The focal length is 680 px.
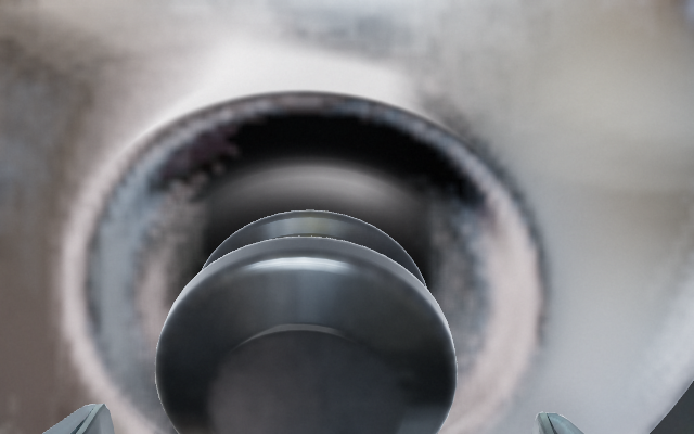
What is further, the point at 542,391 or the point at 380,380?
the point at 542,391

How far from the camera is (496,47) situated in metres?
0.089

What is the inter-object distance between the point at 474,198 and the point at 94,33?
0.057 meters

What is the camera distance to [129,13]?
0.088 metres

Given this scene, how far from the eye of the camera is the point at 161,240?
10.4 centimetres

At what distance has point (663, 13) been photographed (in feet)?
0.305

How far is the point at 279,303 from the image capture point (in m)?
0.084

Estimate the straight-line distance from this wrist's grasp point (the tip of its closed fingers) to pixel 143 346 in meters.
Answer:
0.036

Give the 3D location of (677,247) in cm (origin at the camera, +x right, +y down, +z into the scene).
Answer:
(5.1, 0.5, 10.6)

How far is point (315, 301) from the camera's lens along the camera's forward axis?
8.4cm

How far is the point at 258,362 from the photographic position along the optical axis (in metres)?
0.086

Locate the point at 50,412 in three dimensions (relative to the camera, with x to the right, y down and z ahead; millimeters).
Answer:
(-52, 34, 118)

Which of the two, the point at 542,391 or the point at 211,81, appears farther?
the point at 542,391

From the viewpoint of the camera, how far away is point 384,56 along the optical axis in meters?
0.088

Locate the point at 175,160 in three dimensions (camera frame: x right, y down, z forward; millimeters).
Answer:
(-24, -8, 96)

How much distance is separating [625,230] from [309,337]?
0.051 m

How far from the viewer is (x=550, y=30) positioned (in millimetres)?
90

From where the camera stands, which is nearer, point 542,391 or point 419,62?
point 419,62

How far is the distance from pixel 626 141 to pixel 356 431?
0.182 feet

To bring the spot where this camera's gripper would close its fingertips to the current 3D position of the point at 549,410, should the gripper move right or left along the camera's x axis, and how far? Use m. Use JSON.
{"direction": "right", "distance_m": 0.039}

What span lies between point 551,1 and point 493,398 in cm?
6.4

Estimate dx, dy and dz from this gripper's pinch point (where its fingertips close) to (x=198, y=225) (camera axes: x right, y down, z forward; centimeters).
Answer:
(-1.8, -3.1, 0.7)

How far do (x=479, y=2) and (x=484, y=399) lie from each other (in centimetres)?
6.5
